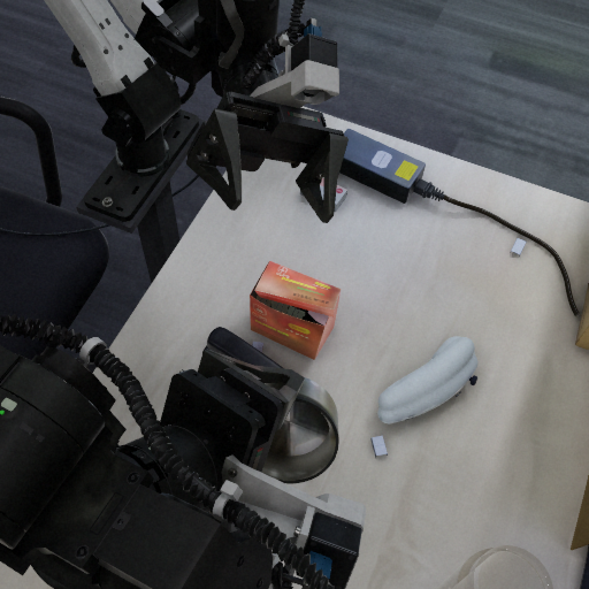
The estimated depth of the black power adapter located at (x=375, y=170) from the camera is 960 mm.
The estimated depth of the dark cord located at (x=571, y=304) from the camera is 893 mm.
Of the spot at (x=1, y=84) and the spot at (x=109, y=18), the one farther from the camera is the spot at (x=1, y=84).
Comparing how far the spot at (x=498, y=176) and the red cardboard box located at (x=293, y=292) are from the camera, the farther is the spot at (x=498, y=176).
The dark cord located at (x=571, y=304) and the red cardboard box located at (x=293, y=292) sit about 356 mm from each other.
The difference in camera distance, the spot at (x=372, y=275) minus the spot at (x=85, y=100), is -1167 mm.
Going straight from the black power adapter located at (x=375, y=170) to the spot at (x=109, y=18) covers 378 mm.
